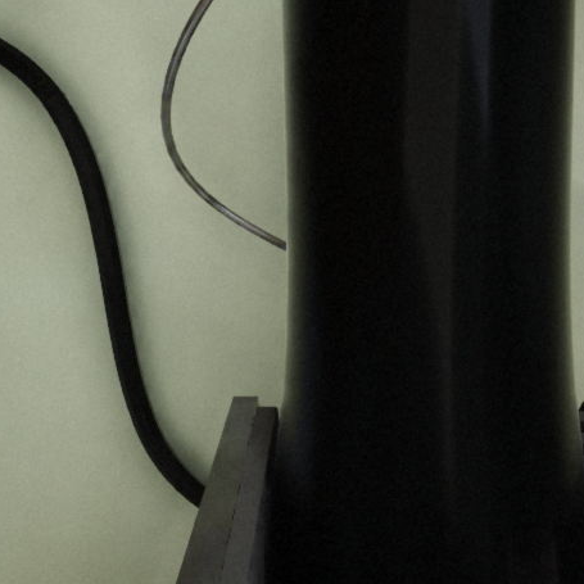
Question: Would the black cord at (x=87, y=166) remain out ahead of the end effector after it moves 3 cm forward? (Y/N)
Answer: Y.

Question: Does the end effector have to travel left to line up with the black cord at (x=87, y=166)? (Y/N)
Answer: Y.

